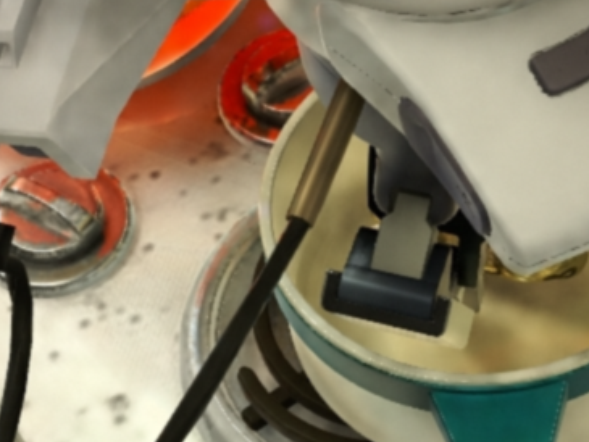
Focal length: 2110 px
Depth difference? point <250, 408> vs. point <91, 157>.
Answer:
6.5 inches.
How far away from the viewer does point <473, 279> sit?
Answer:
22.6 inches.
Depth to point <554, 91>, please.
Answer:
16.4 inches.
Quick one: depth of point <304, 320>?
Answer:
22.6 inches.
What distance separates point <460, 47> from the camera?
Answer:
16.4 inches.
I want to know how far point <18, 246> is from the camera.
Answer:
26.7 inches.
